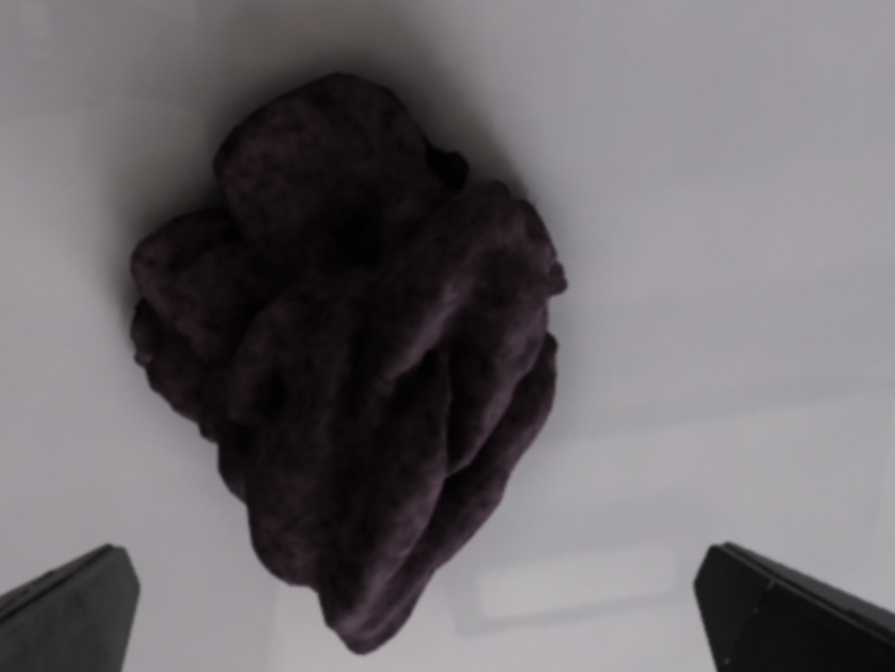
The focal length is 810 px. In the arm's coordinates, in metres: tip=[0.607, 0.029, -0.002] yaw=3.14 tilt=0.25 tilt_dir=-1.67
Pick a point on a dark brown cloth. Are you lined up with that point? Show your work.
Dark brown cloth: at (323, 340)
Going straight down, the gripper lands at: (410, 446)
Error right in the picture ≈ -0.015 m
Error up in the picture ≈ 0.015 m
Picture right, in the arm's axes = (cos(yaw), sin(yaw)) = (cos(3.14), sin(3.14)) = (-1.000, 0.002)
Picture up, in the arm's axes = (-sin(yaw), cos(yaw)) = (-0.002, -1.000)
Move = error right · picture right + error up · picture up = -0.015 · (-1.000, 0.002) + 0.015 · (-0.002, -1.000) = (0.015, -0.015) m
New position = tip + move = (0.607, 0.029) + (0.015, -0.015) = (0.622, 0.014) m
Length of the move = √(0.015² + (-0.015)²) = 0.021 m
Lined up (within 0.02 m)? 0.021 ≥ 0.02, so no
